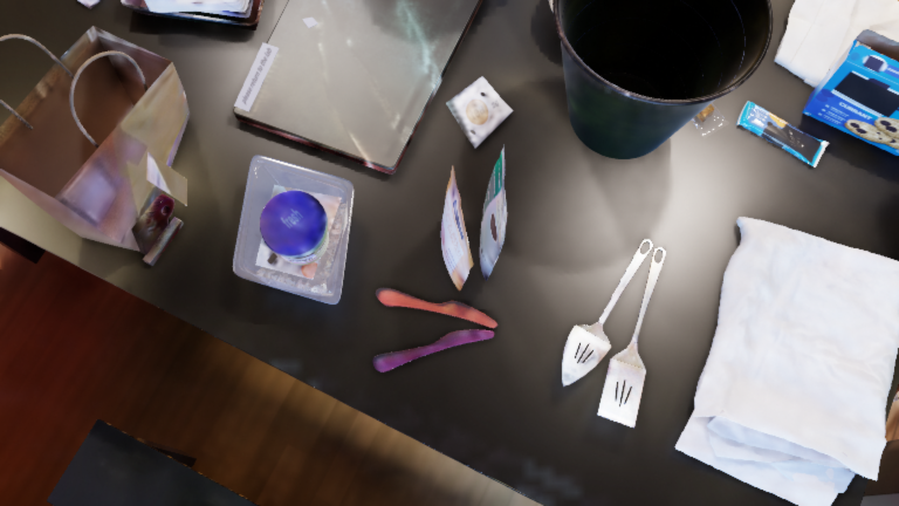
<question>The small white packet near x=479, y=114 — how wide is it in reality?</question>
<answer>about 82 mm</answer>
<question>Which is farther out, the small white packet near x=479, y=114 or the brown paper bag near x=108, y=179?</question>
<answer>the small white packet</answer>
